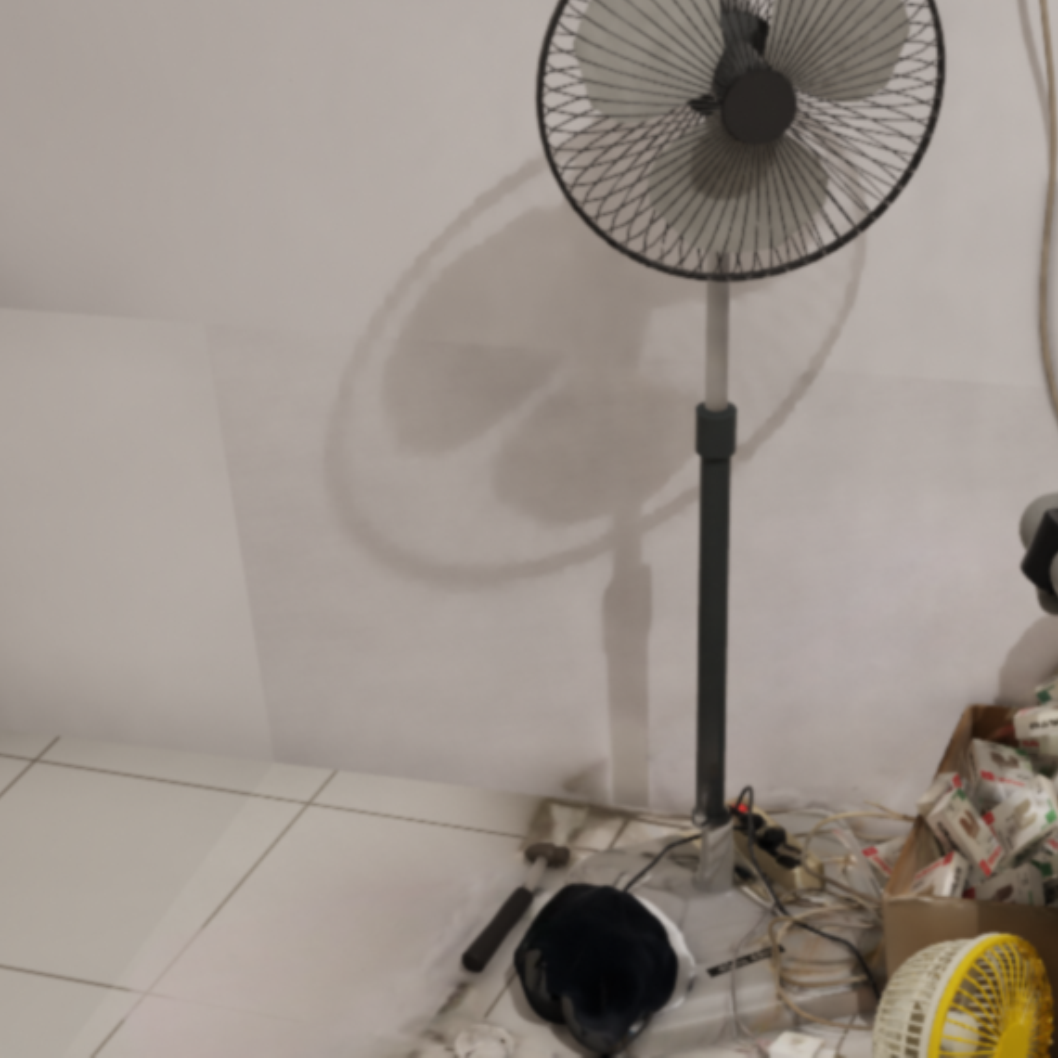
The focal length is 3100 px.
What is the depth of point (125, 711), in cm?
404.2
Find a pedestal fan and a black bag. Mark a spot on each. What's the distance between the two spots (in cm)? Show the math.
Pedestal fan: at (745, 58), depth ≈ 297.3 cm
Black bag: at (613, 982), depth ≈ 340.9 cm
Gap across the image ≈ 96.3 cm
Depth gap = 340.9 - 297.3 = 43.6 cm
Distance = sqrt(gap across the image^2 + depth gap^2) = sqrt(96.3^2 + 43.6^2) = 105.7 cm
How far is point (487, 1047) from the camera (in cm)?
342.2
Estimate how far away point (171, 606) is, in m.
3.94
